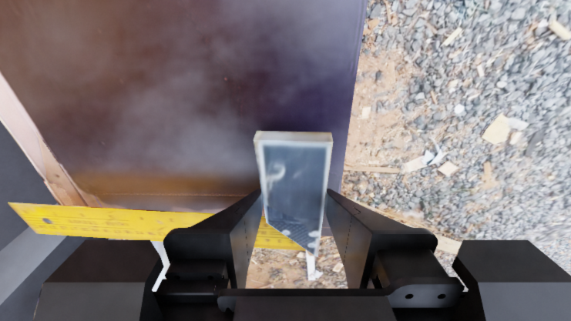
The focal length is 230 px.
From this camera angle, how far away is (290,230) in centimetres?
17.9

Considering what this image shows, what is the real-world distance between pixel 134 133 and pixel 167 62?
6.5 centimetres

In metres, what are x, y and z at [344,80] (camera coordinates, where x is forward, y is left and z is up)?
(0.150, -0.038, 0.051)

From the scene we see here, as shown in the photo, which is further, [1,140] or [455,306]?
[1,140]

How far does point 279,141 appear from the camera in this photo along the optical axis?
0.444 ft

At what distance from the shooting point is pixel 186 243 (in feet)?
0.324

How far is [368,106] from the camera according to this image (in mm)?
773

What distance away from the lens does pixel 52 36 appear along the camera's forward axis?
141mm

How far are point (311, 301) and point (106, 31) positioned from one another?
0.586 feet

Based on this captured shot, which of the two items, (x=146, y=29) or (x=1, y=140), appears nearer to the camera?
(x=146, y=29)

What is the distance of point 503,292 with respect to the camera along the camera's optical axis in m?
0.076

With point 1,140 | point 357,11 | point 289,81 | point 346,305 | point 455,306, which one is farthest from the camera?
point 1,140

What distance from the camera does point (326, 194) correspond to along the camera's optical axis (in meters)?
0.161

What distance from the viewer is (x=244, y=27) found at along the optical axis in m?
0.135

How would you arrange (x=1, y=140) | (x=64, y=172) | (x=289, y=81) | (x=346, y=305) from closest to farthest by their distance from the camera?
(x=346, y=305), (x=289, y=81), (x=64, y=172), (x=1, y=140)

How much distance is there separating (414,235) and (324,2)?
0.408 feet

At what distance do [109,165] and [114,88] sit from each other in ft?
0.242

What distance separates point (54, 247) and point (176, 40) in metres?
0.441

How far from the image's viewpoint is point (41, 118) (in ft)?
0.566

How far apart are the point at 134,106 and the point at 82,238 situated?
82.8 centimetres

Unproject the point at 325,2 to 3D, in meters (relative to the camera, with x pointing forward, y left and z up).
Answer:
(0.127, -0.022, 0.085)

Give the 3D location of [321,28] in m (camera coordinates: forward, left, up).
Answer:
(0.134, -0.021, 0.076)
